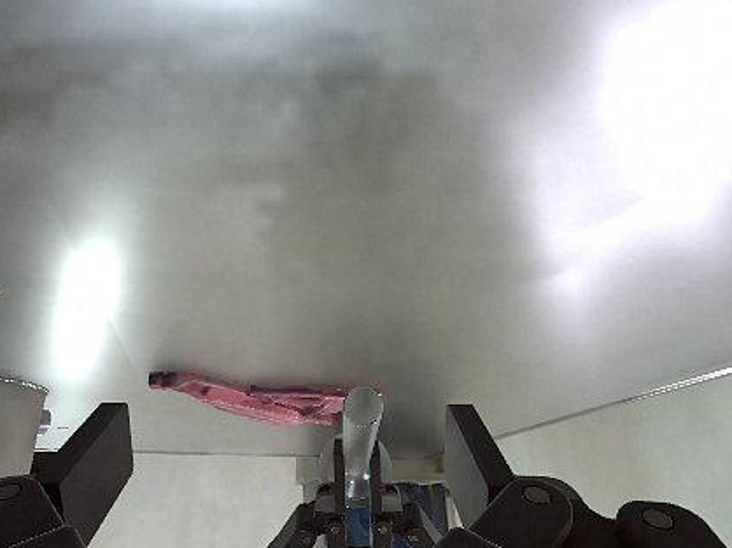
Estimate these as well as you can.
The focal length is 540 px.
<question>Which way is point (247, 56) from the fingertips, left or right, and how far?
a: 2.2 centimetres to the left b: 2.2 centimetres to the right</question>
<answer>a: 2.2 centimetres to the left</answer>
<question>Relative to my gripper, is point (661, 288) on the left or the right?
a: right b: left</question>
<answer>a: right</answer>
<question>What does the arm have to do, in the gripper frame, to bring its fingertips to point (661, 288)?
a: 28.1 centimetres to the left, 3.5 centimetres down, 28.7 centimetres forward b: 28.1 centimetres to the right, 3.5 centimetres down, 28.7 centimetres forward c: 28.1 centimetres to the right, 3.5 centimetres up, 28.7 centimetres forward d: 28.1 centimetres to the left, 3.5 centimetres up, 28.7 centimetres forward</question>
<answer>b: 28.1 centimetres to the right, 3.5 centimetres down, 28.7 centimetres forward</answer>
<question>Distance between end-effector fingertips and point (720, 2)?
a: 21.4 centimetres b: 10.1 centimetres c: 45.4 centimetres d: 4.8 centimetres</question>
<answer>a: 21.4 centimetres</answer>
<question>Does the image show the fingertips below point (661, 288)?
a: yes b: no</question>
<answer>a: yes</answer>
